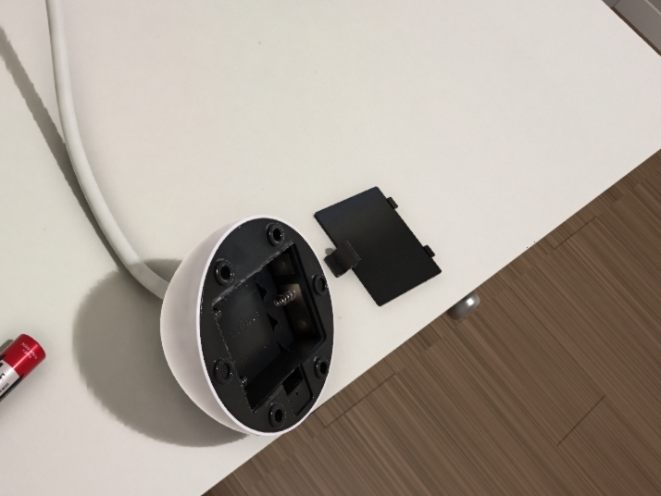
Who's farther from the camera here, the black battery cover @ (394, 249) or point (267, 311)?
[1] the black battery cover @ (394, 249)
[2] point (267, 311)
1

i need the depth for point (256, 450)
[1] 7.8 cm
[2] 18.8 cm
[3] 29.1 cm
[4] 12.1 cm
3

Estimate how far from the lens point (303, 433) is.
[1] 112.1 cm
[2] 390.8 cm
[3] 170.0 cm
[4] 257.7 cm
1

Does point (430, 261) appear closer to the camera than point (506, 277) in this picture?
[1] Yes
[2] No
1

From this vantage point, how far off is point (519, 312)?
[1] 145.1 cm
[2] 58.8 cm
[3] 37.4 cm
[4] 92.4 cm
1

